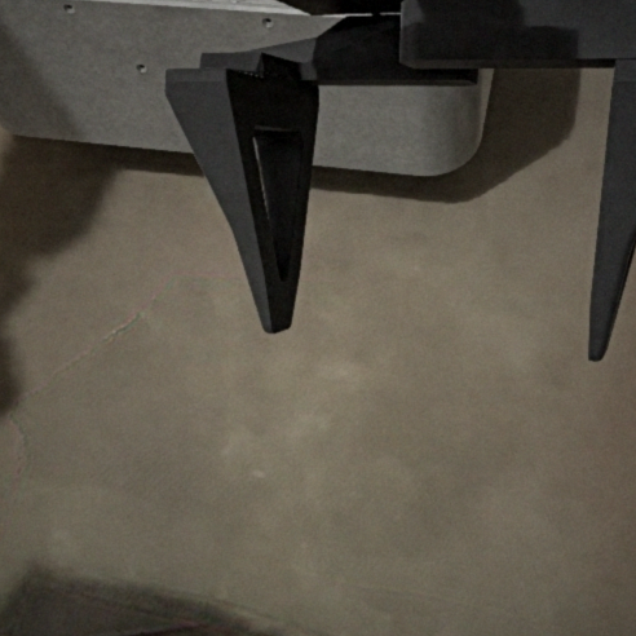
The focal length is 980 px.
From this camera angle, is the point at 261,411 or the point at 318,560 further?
the point at 261,411

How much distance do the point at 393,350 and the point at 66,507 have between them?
0.315 m

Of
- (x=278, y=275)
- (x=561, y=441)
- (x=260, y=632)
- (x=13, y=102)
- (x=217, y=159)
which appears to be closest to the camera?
(x=217, y=159)

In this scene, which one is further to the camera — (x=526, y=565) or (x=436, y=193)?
(x=436, y=193)

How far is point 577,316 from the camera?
87.9cm

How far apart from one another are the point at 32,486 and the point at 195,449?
0.145 m

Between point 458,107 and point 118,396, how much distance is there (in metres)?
0.394

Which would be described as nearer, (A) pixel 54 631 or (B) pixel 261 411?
(A) pixel 54 631

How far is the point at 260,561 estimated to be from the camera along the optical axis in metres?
0.800

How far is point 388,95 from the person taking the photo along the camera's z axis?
0.815 m

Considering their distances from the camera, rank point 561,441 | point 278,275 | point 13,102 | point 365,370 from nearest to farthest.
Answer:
point 278,275 → point 561,441 → point 365,370 → point 13,102

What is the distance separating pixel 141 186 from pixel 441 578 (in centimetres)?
50.2

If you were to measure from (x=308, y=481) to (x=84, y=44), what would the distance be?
16.53 inches

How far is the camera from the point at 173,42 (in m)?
0.817

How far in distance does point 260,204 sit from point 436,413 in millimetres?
598

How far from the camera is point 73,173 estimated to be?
103.6 centimetres

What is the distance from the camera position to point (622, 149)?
22.7cm

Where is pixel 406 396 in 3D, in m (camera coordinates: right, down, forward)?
(0.077, 0.068, 0.859)

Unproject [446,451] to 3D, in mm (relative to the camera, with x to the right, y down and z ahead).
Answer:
(108, 113, 829)

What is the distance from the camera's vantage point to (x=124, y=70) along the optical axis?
0.863 m

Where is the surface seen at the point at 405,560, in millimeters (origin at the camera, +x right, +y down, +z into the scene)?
(70, 194, 787)

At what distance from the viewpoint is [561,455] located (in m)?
0.815

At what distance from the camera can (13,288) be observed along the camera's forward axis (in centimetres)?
96.9
